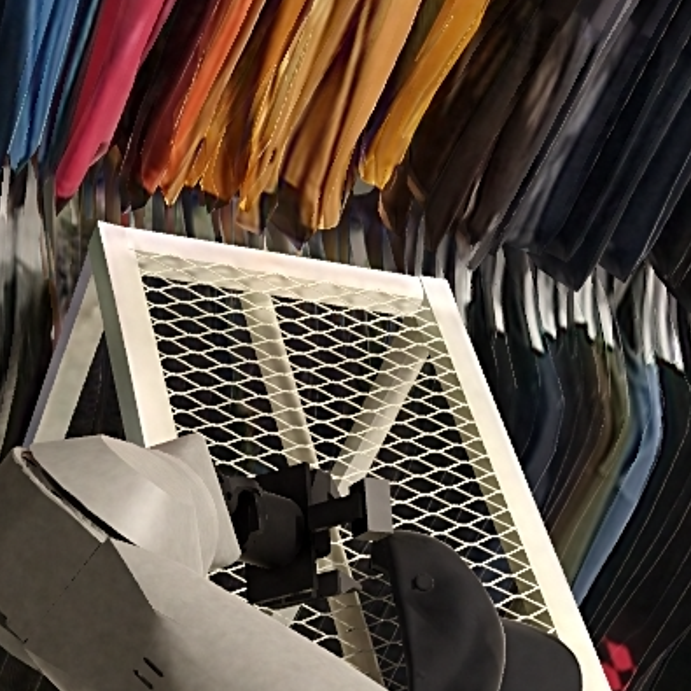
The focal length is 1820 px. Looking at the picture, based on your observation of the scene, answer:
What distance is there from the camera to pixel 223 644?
0.799 metres

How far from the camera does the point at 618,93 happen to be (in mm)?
1977

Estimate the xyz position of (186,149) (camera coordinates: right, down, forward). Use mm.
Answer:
(-162, -199, 1875)

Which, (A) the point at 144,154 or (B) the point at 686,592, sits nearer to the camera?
(A) the point at 144,154

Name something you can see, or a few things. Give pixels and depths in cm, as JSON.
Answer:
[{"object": "white rack", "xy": [518, 527], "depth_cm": 172.0}, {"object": "black cap", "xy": [443, 628], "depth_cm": 144.3}]

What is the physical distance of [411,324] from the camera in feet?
6.580

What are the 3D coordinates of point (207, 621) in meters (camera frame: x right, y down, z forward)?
(-0.061, 0.123, 0.807)

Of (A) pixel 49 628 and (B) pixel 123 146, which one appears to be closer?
(A) pixel 49 628

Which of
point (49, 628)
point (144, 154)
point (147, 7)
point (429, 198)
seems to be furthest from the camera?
point (429, 198)

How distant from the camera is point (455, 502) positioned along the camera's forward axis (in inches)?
88.32

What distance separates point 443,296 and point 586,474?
463mm

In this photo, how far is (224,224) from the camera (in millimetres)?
2143

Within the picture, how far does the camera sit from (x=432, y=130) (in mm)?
1994

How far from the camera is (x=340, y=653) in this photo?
7.799 ft

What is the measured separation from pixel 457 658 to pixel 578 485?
93.8 cm

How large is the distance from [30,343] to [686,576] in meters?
0.982

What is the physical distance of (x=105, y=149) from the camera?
6.113ft

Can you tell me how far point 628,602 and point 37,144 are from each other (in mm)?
1138
